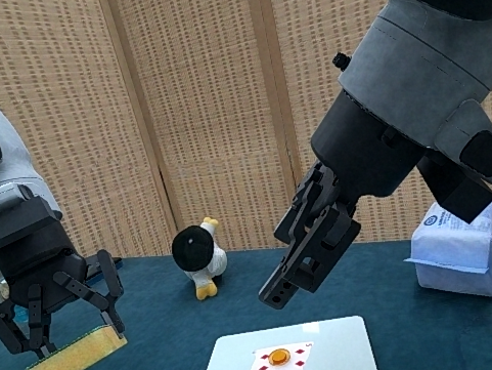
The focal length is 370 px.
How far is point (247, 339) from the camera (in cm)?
54.2
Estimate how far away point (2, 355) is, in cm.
65.3
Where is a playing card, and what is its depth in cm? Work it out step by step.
Pixel: (298, 361)
Edges: (252, 364), (307, 357)
Size in pixels = √((307 − 252)² + (364 − 357)²) = 55 px
Real size ≈ 7.4 cm
Distance from the camera = focal length × real size / size in pixels = 370 × 7.4 / 55 = 49.8 cm
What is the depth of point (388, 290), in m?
0.600
